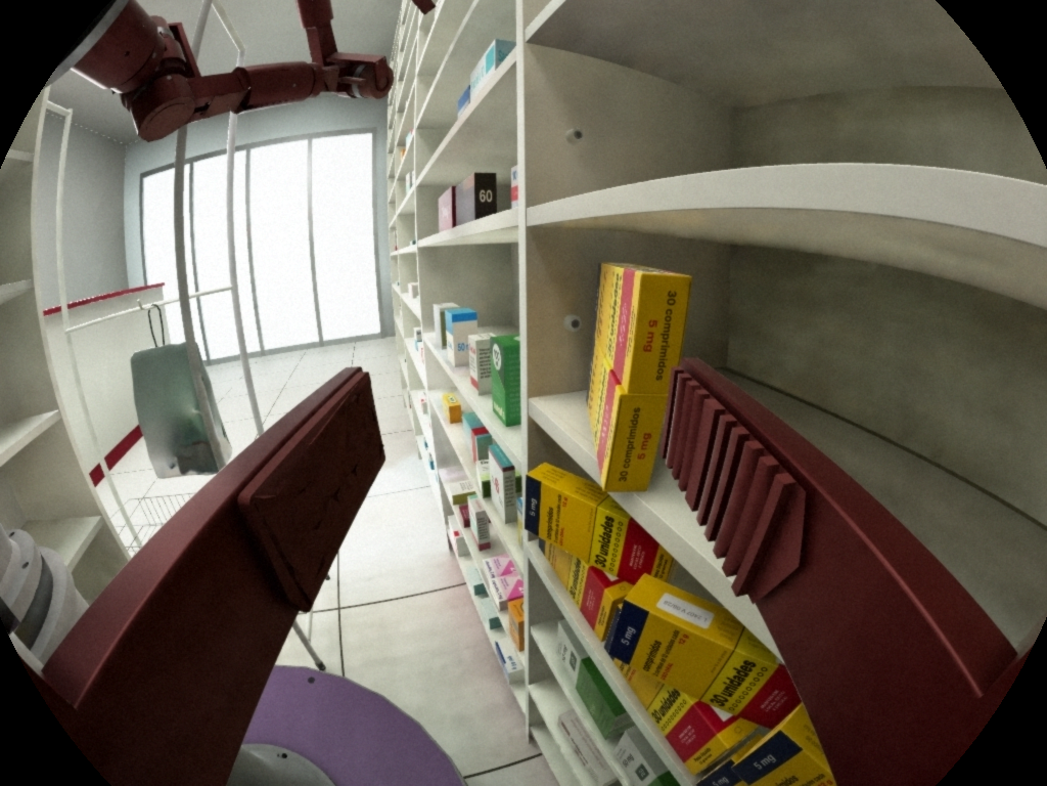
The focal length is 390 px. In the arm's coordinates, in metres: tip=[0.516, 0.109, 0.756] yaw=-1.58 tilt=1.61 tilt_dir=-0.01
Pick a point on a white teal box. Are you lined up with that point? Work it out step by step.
White teal box: pixel (503, 480)
Going straight down, the gripper lands: below the picture
Offset right in the picture ≈ -0.025 m
Offset up in the picture ≈ 0.314 m
Picture right, in the arm's axes = (cos(yaw), sin(yaw)) = (cos(-1.58), sin(-1.58)) = (-0.009, -1.000)
Picture up, in the arm's axes = (-sin(yaw), cos(yaw)) = (1.000, -0.009)
Move = offset right · picture right + offset up · picture up = -0.025 · (-0.009, -1.000) + 0.314 · (1.000, -0.009) = (0.314, 0.022) m
Target = tip + move = (0.516, 0.109) + (0.314, 0.022) = (0.830, 0.131) m
Distance to move = √(0.314² + 0.022²) = 0.315 m
Lined up (within 0.02 m)? 0.315 ≥ 0.02, so no
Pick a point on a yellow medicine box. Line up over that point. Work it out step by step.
Yellow medicine box: pixel (628, 434)
Going straight down, the gripper lands: below the picture
Offset right in the picture ≈ 0.047 m
Offset up in the picture ≈ 0.082 m
Picture right, in the arm's axes = (cos(yaw), sin(yaw)) = (cos(-1.58), sin(-1.58)) = (-0.009, -1.000)
Picture up, in the arm's axes = (-sin(yaw), cos(yaw)) = (1.000, -0.009)
Move = offset right · picture right + offset up · picture up = 0.047 · (-0.009, -1.000) + 0.082 · (1.000, -0.009) = (0.082, -0.048) m
Target = tip + move = (0.516, 0.109) + (0.082, -0.048) = (0.598, 0.061) m
Distance to move = √(0.082² + (-0.048)²) = 0.095 m
Already lined up (within 0.02 m)? 0.095 ≥ 0.02, so no
